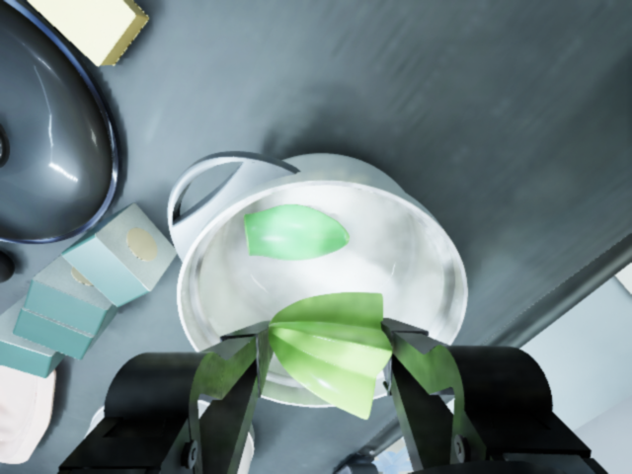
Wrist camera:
Which of the point at 511,268 and the green vegetable at 294,231 is at the greater distance from the camera? -> point at 511,268
Say the depth of the point at 426,410. Give it in millimeters. Leave out the unit. -> 110
how far the green vegetable at 294,231 from the green block at 59,335
Give it in millimeters. Leave out the unit. -> 134
From where this photo was taken, how far away is the green block at 59,335? Give it in millimeters. Leave out the unit. -> 171
What's the camera depth reading for the point at 326,52? Give it in millimeters. Leave out the unit. -> 142
Estimate the real-world distance between the point at 328,37 and the point at 326,52. Give it in millimeters. Leave out the unit. -> 6
